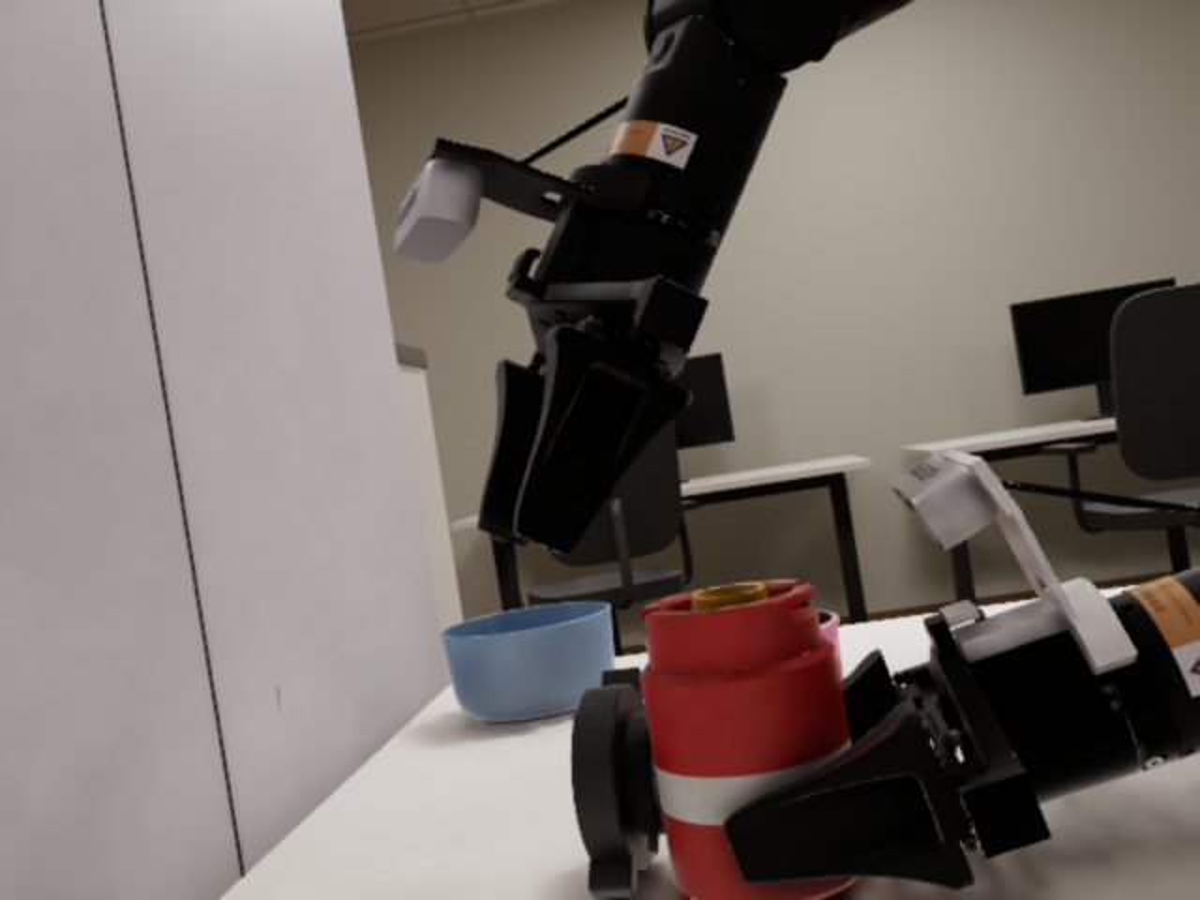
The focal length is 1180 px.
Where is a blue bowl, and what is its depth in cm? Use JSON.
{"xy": [497, 653], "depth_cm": 71.7}
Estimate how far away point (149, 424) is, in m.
0.519
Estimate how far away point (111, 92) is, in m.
0.533
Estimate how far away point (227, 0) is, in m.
0.696
